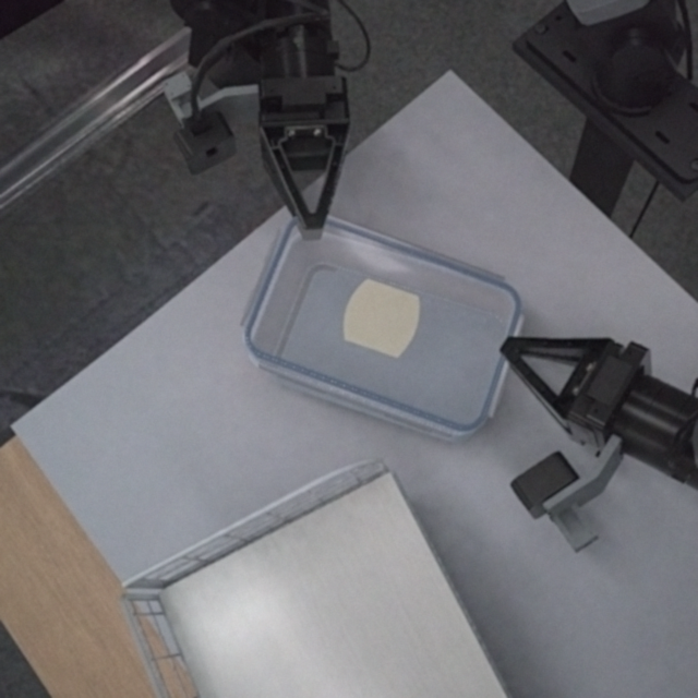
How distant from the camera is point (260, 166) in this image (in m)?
1.51

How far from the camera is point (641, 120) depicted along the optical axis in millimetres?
744

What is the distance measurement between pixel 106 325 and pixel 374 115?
581mm

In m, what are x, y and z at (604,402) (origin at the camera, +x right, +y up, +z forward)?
(0.166, -0.035, 0.568)

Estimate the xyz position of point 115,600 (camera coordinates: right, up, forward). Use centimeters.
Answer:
(-19.3, -20.8, 72.3)

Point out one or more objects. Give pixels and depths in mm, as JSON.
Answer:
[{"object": "blue rimmed clip lid", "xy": [405, 334], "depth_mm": 649}]

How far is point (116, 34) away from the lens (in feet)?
5.29

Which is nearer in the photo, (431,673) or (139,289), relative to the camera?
(431,673)

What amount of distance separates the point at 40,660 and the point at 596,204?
687 mm

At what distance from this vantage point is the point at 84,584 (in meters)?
0.73

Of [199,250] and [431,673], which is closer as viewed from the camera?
[431,673]

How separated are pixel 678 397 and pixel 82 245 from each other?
3.819 ft

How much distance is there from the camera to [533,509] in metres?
0.59

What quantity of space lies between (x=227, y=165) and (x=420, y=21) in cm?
42.9

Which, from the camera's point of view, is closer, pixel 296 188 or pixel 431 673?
pixel 431 673

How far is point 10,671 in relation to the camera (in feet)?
4.34

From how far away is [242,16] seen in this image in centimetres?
63.6

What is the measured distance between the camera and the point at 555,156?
4.765 ft
